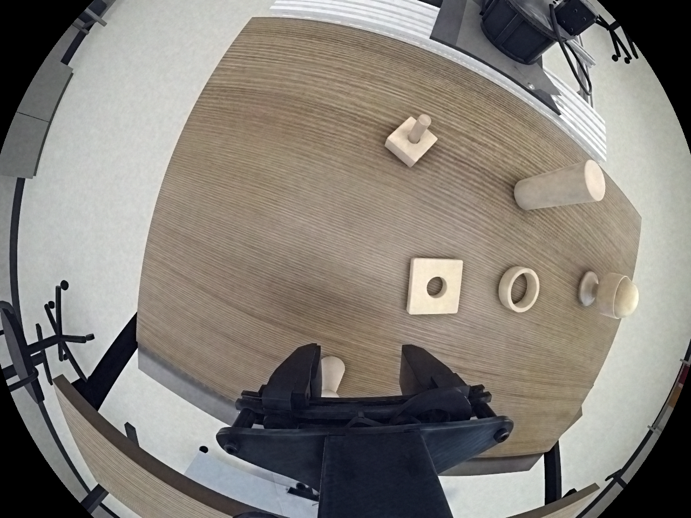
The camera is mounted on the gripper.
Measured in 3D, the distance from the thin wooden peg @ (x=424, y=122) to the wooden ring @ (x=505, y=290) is 16 cm.
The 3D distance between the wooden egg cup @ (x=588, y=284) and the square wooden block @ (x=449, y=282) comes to 20 cm.
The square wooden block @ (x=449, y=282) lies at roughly 19 cm from the camera.
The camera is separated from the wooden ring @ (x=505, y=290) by 19 cm.
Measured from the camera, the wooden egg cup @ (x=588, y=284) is 19 cm away.
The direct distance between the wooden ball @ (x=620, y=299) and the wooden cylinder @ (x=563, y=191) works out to 14 cm.
